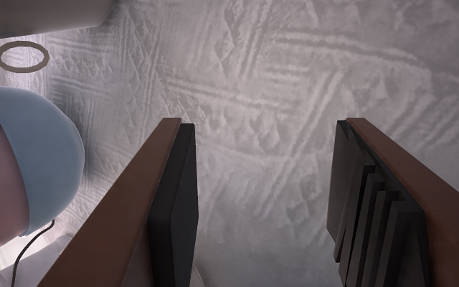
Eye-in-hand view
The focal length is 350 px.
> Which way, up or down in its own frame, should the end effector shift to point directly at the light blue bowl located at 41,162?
down
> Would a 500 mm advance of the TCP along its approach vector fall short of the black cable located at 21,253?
nope
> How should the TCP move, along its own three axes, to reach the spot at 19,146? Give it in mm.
150 mm to the left, then 59 mm down, then 144 mm forward
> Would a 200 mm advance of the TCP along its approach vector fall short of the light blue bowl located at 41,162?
nope
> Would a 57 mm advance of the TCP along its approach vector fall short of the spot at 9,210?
yep
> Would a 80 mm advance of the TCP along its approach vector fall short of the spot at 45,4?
yep
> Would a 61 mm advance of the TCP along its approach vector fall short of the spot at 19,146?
yep
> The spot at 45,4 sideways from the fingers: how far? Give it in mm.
105 mm to the left
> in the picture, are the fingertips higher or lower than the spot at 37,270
higher
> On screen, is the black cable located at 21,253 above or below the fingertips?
below
